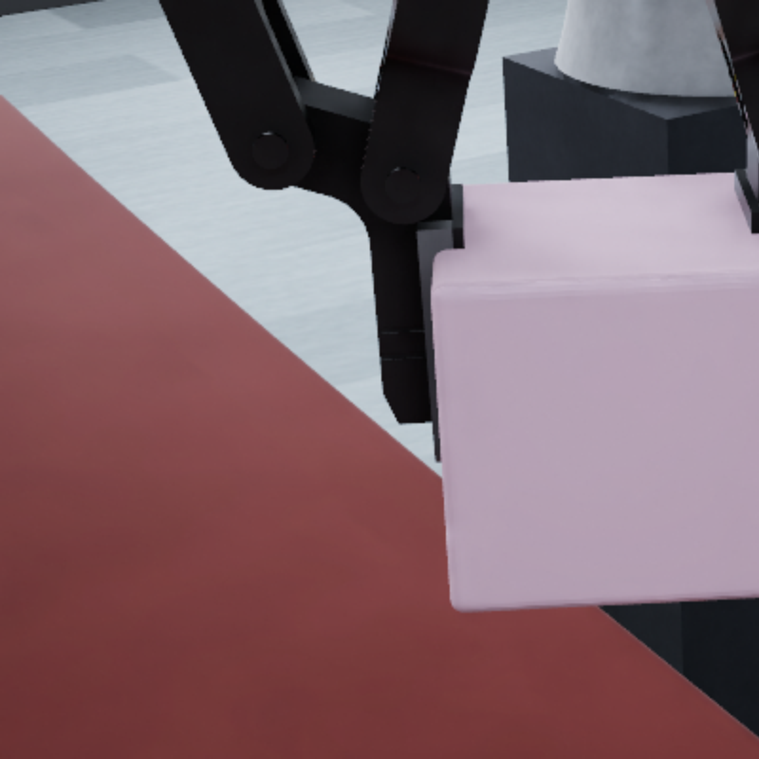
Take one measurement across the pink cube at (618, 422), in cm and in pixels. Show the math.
True span ≈ 6.7 cm
Edge pixels: (607, 178), (627, 605)
Span in pixels = √((627 − 607)² + (605 − 178)²) = 427 px
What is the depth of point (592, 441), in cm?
32.9
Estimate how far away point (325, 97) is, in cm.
33.7
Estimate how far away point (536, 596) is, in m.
0.338
